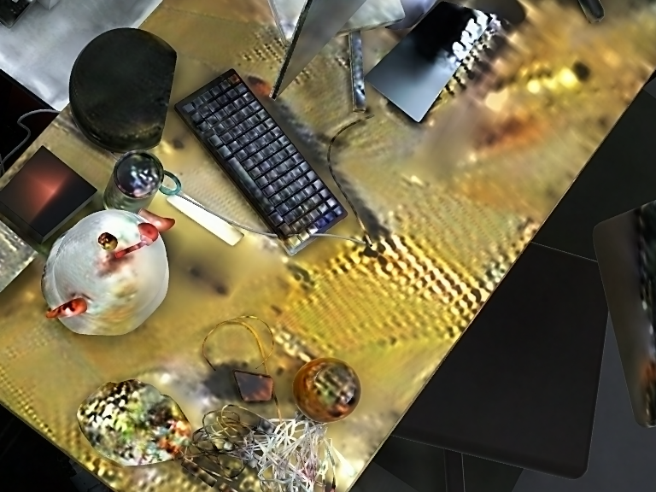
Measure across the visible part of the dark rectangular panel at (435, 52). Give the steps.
True size ≈ 11.2 cm
Edges: (409, 31), (456, 69)
Apparent size = sqrt((456 - 409)^2 + (69 - 31)^2) = 60 px
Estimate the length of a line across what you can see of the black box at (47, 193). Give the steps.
True size ≈ 12.4 cm
Edges: (18, 226), (70, 168)
Apparent size = sqrt((70 - 18)^2 + (226 - 168)^2) = 78 px
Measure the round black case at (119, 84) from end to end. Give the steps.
True size ≈ 21.1 cm
Edges: (107, 150), (131, 28)
Apparent size = sqrt((131 - 107)^2 + (150 - 28)^2) = 124 px
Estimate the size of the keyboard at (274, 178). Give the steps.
True size ≈ 31.9 cm
Edges: (202, 87), (317, 233)
Apparent size = sqrt((317 - 202)^2 + (233 - 87)^2) = 186 px
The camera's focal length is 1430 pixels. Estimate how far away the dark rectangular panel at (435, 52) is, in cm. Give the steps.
Depth = focal length * true size / apparent size = 1430 * 11.2 / 60 = 266.9 cm
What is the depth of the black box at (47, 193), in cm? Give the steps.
Depth = focal length * true size / apparent size = 1430 * 12.4 / 78 = 227.3 cm
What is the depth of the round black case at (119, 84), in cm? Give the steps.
Depth = focal length * true size / apparent size = 1430 * 21.1 / 124 = 243.3 cm
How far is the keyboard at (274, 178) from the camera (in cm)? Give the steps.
Depth = focal length * true size / apparent size = 1430 * 31.9 / 186 = 245.3 cm
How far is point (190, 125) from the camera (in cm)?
241.8
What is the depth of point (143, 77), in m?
2.363
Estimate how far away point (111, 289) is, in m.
2.148
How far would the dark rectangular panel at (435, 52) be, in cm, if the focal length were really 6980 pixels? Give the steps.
Depth = focal length * true size / apparent size = 6980 * 11.2 / 60 = 1302.9 cm
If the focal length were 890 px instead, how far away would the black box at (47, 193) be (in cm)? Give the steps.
Depth = focal length * true size / apparent size = 890 * 12.4 / 78 = 141.5 cm
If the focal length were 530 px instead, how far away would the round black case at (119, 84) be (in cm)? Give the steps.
Depth = focal length * true size / apparent size = 530 * 21.1 / 124 = 90.2 cm
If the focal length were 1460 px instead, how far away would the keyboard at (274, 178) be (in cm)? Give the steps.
Depth = focal length * true size / apparent size = 1460 * 31.9 / 186 = 250.4 cm
